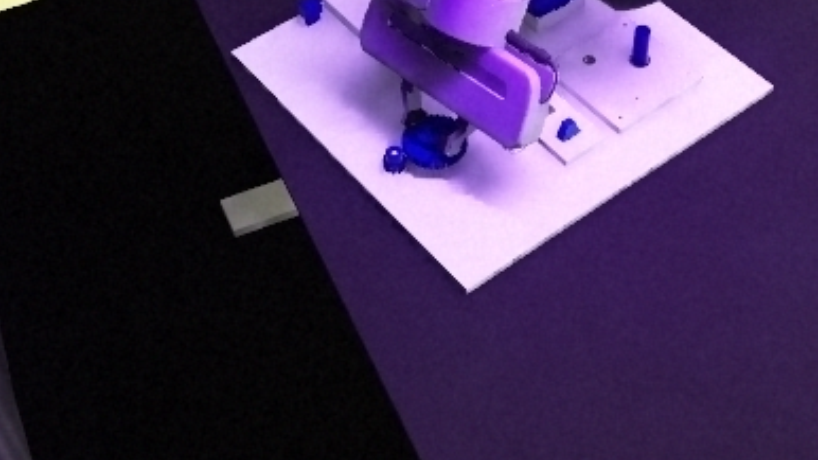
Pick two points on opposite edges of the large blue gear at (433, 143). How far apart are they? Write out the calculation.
Physical size ≈ 4.9 cm
Edges: (421, 123), (448, 167)
Size in pixels = √((448 − 421)² + (167 − 123)²) = 52 px
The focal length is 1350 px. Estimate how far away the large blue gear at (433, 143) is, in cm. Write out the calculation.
Distance from the camera = focal length × physical size / size in pixels = 1350 × 4.9 / 52 = 127.2 cm
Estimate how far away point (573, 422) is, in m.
1.102
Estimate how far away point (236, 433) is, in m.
1.955
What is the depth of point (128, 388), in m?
2.003
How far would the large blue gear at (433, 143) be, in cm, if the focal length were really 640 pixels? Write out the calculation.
Distance from the camera = focal length × physical size / size in pixels = 640 × 4.9 / 52 = 60.3 cm
